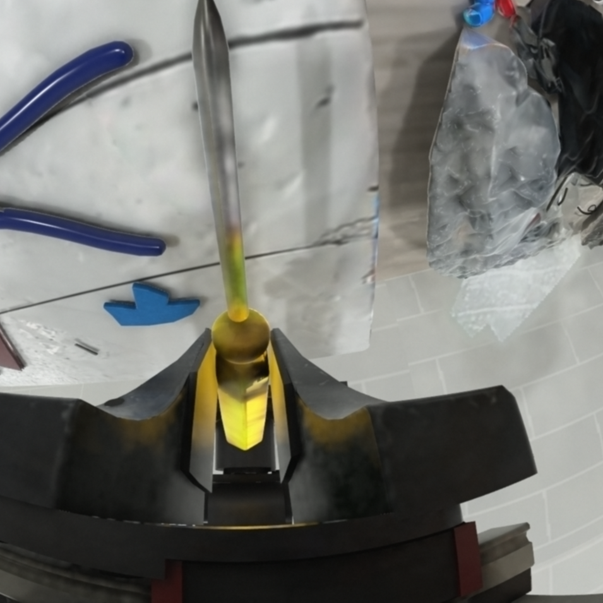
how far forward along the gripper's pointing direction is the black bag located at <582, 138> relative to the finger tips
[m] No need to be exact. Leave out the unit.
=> 0.19
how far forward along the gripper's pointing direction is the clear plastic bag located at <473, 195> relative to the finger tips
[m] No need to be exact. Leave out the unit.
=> 0.19
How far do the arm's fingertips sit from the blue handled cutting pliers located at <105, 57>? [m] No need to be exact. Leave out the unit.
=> 0.11
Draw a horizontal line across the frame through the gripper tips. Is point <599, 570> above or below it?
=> below
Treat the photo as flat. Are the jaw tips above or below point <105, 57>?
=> below
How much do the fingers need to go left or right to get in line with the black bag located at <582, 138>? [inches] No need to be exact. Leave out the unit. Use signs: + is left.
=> -15
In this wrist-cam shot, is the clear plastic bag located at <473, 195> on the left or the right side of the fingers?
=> right
